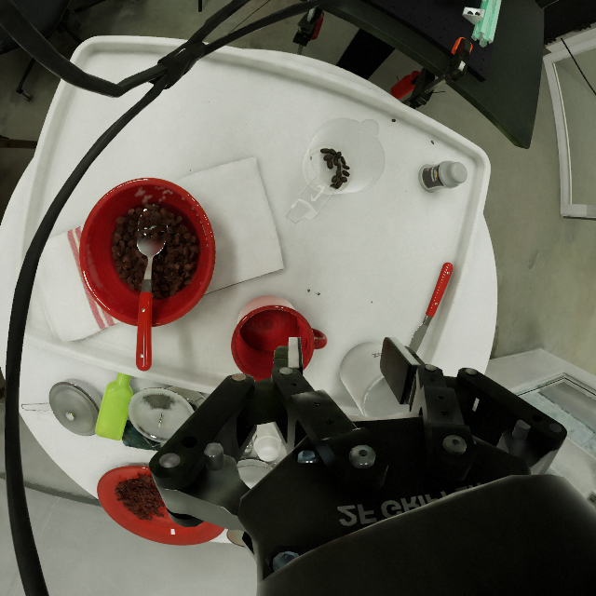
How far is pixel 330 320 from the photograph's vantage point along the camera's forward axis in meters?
0.404

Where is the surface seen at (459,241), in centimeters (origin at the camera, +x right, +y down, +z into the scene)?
(24.8, -8.6, 40.8)

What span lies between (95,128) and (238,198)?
231 millimetres

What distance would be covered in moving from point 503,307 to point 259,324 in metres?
1.512

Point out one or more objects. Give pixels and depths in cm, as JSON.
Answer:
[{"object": "red-handled spoon", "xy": [144, 308], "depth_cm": 29.6}, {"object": "red plate", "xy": [195, 536], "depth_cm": 45.4}, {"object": "red bowl", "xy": [119, 204], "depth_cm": 28.7}, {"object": "clear plastic measuring cup", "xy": [368, 159], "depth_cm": 31.3}]

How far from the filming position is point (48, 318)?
0.316m

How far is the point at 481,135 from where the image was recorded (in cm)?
112.0

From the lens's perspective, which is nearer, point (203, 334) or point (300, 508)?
point (300, 508)

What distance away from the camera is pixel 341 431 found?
0.076m

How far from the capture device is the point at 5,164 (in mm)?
781

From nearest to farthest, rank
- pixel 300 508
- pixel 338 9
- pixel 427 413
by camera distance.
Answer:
pixel 300 508 < pixel 427 413 < pixel 338 9

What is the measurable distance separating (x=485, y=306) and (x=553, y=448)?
1.517 feet

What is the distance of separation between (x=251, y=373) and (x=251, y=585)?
0.602m

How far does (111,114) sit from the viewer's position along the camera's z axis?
0.289m

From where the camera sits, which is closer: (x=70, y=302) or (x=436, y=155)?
(x=70, y=302)

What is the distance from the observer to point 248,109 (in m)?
0.323

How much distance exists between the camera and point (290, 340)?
0.153 metres

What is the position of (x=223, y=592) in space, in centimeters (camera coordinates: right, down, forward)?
(-17.1, 67.2, 42.9)
